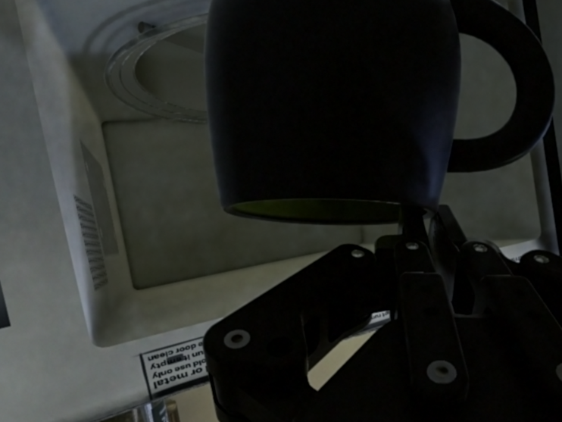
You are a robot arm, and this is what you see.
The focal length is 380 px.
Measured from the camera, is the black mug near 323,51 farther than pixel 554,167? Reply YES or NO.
NO
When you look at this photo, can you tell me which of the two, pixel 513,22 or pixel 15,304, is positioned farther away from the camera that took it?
pixel 15,304
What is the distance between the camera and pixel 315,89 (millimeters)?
119 millimetres
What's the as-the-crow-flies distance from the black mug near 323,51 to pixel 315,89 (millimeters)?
11 millimetres
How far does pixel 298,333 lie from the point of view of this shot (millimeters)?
88 millimetres
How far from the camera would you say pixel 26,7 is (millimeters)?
246 millimetres
